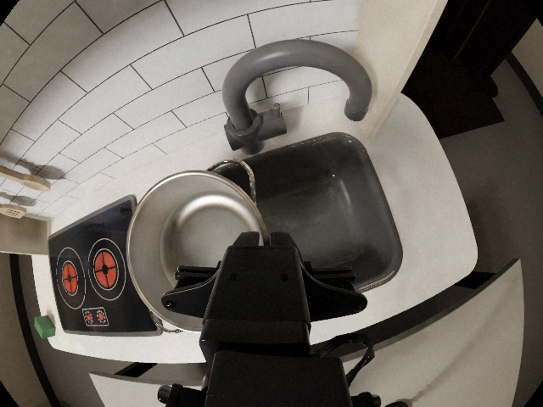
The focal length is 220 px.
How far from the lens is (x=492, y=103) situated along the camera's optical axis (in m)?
0.76

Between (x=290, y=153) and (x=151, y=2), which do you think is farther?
(x=290, y=153)

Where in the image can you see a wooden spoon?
(41,184)

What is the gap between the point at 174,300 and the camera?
3.68 inches

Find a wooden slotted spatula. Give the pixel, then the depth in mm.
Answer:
[19, 211], 187 mm

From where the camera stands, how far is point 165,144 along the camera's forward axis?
251 mm

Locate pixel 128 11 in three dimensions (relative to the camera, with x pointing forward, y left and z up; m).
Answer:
(0.084, 0.093, 0.124)

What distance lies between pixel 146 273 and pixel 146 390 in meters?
0.42

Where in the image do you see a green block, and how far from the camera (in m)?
[47, 319], 0.243 m

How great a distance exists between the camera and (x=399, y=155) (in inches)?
9.18

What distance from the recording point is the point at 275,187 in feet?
0.99

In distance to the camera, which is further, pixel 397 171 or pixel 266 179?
pixel 266 179

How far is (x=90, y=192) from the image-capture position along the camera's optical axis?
27.8cm

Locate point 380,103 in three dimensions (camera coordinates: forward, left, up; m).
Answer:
(0.179, -0.103, 0.094)

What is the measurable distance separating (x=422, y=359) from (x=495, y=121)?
4.311ft

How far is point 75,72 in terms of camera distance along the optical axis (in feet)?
0.34

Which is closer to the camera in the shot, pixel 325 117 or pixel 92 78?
pixel 92 78

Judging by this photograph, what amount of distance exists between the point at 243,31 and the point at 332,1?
0.248 feet

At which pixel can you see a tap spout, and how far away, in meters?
(309,53), 0.115 meters

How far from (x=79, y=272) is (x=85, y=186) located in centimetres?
14.1

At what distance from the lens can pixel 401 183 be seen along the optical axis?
0.23m

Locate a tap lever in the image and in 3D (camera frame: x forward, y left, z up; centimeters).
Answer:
(279, 119), at (21.6, -0.8, 8.6)
